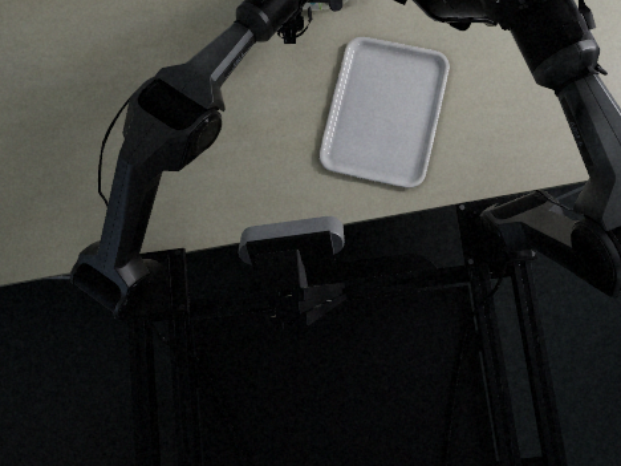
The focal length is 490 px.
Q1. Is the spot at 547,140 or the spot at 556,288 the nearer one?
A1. The spot at 547,140.

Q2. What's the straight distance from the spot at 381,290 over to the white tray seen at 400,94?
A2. About 14 inches.

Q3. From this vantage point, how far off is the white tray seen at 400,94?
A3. About 35 inches.

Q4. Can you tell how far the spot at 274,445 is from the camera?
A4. About 34 inches.

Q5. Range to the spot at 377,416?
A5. About 33 inches.

